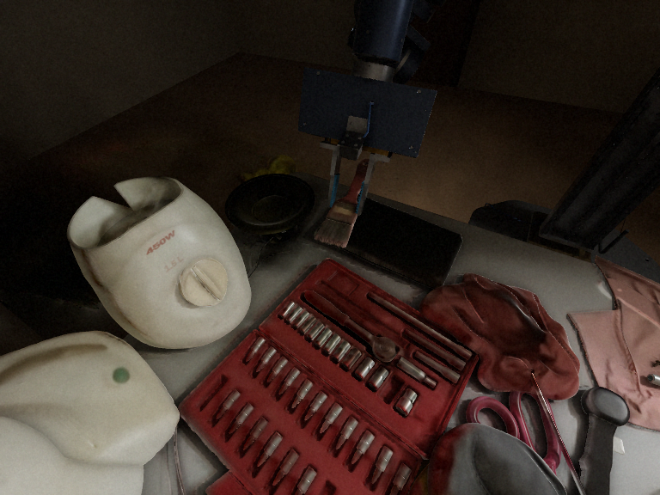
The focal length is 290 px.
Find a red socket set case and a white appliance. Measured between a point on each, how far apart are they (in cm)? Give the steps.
Red socket set case: at (286, 441), depth ≈ 30.1 cm
White appliance: at (174, 259), depth ≈ 28.3 cm
Gap across the image ≈ 21.8 cm
Depth gap = 30.1 − 28.3 = 1.8 cm
Straight-line distance = √(gap across the image² + depth gap²) = √(21.8² + 1.8²) = 21.9 cm
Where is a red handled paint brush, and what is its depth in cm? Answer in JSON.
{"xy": [345, 222], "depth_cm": 41.2}
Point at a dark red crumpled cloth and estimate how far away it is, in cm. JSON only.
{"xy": [512, 333], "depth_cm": 33.0}
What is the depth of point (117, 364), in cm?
28.6
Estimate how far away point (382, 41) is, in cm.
31.2
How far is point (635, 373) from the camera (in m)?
0.330
